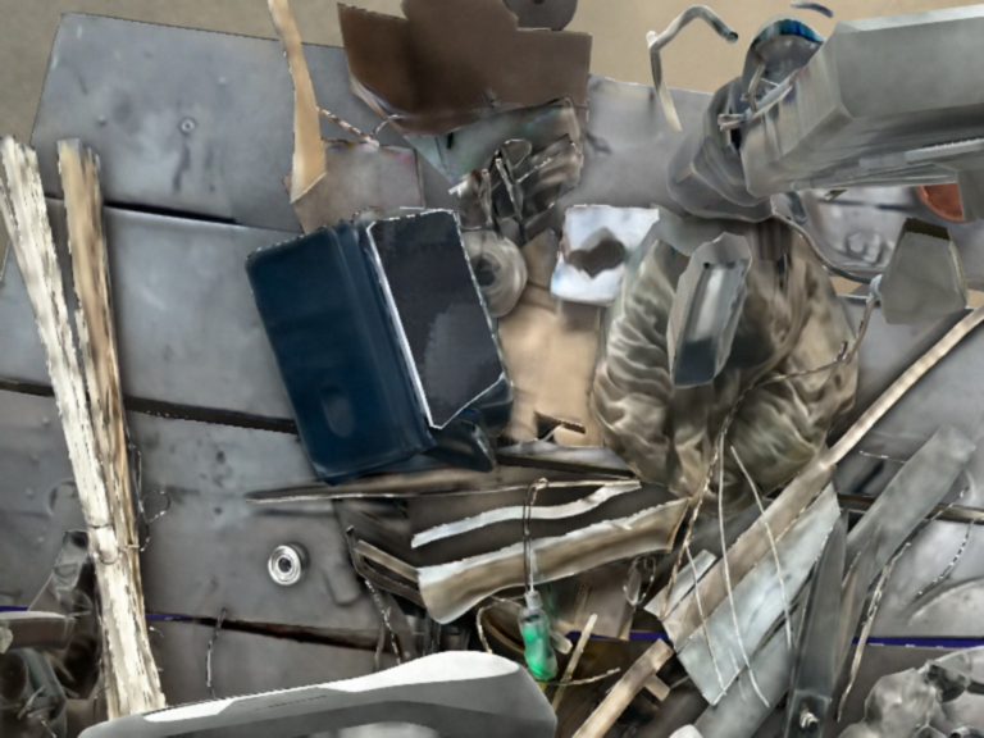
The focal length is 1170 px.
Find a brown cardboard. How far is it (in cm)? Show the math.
Pixel: (456, 90)
Edges: (376, 113), (588, 113)
Span in pixels = 588 - 376 = 212 px
Real span ~ 16.5 cm
Distance from the camera = focal length * real span / span in pixels = 1170 * 16.5 / 212 = 91.1 cm
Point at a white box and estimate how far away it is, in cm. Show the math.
Pixel: (587, 276)
Edges: (593, 304), (613, 206)
Span in pixels = sqrt((613 - 593)**2 + (304 - 206)**2) = 100 px
Real span ~ 7.7 cm
Distance from the camera = focal length * real span / span in pixels = 1170 * 7.7 / 100 = 90.1 cm
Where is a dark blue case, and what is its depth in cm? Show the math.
Pixel: (365, 332)
Edges: (342, 219), (420, 452)
Span in pixels = sqrt((420 - 342)**2 + (452 - 219)**2) = 246 px
Real span ~ 17.8 cm
Distance from the camera = focal length * real span / span in pixels = 1170 * 17.8 / 246 = 84.7 cm
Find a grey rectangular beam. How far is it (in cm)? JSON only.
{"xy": [912, 98], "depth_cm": 33.4}
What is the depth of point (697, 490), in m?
0.864
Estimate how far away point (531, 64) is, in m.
0.887
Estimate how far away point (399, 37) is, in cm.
87.7
